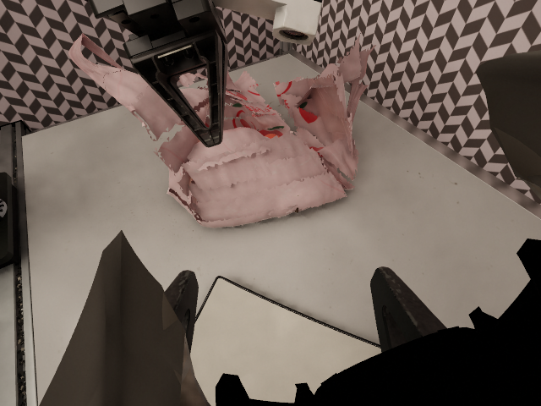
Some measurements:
Q1. How far back from the lens is the pink bag located at (273, 177)? Answer in a sentence.
A1. It's roughly 39.6 cm from the lens.

Q2. How far back from the lens is the spot at pixel (254, 260)? Answer in a sentence.
A2. It's roughly 39.7 cm from the lens.

Q3. How far back from the lens is the spot at pixel (475, 239)? Answer in a sentence.
A3. It's roughly 40.7 cm from the lens.

Q4. How far back from the lens is the spot at pixel (270, 109)? Answer in a sentence.
A4. It's roughly 55.2 cm from the lens.

Q5. How far back from the lens is the spot at pixel (325, 142)? Answer in a sentence.
A5. It's roughly 54.3 cm from the lens.

Q6. How far back from the lens is the spot at pixel (317, 57)? Answer in a sentence.
A6. It's roughly 76.8 cm from the lens.

Q7. Between the spot at pixel (349, 254) and the spot at pixel (95, 24), what's closest to the camera? Answer in a sentence.
A7. Pretty sure it's the spot at pixel (349, 254).

